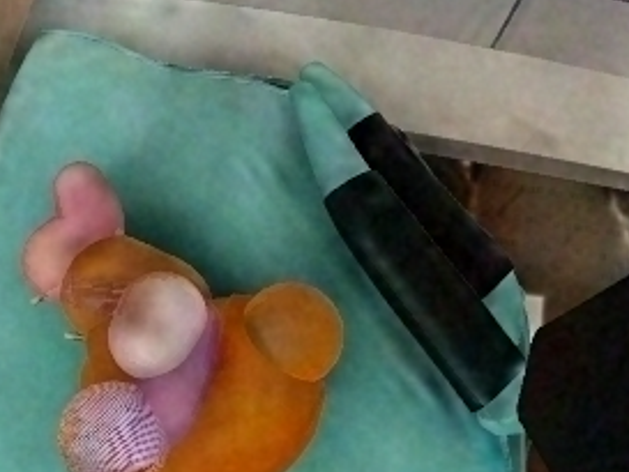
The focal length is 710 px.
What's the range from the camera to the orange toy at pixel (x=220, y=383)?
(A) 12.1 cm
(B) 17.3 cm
A
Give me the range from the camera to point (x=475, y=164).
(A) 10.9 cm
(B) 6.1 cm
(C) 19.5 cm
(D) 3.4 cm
C
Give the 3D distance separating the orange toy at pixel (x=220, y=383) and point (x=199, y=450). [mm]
12 mm
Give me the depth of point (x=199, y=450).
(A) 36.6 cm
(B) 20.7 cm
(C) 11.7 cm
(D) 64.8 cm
C
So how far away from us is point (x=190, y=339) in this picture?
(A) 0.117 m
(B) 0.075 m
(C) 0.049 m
A
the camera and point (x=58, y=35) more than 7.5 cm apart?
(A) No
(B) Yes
B
